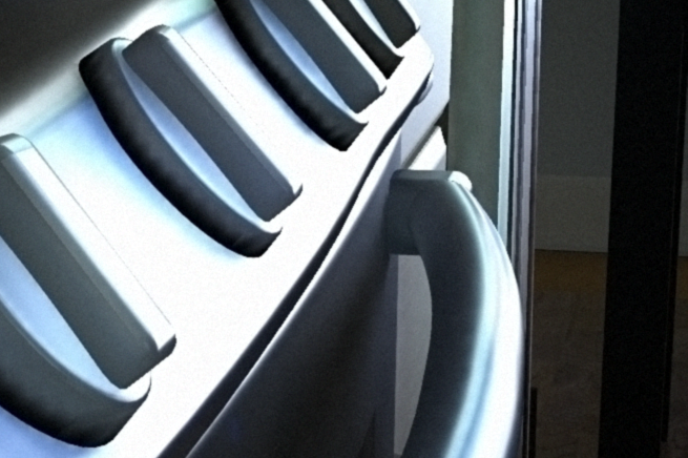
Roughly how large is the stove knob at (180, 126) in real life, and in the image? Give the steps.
True size ≈ 5.7 cm
Edges: (107, 41), (276, 238)
Size in the image = √((276 − 107)² + (238 − 41)²) = 260 px
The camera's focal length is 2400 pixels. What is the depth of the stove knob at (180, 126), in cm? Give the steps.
Depth = focal length × true size / size in the image = 2400 × 5.7 / 260 = 52.6 cm
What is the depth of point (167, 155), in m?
0.51
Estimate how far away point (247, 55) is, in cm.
62.6
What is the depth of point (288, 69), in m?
0.62
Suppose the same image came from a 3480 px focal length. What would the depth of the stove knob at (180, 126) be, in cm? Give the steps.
Depth = focal length × true size / size in the image = 3480 × 5.7 / 260 = 76.3 cm
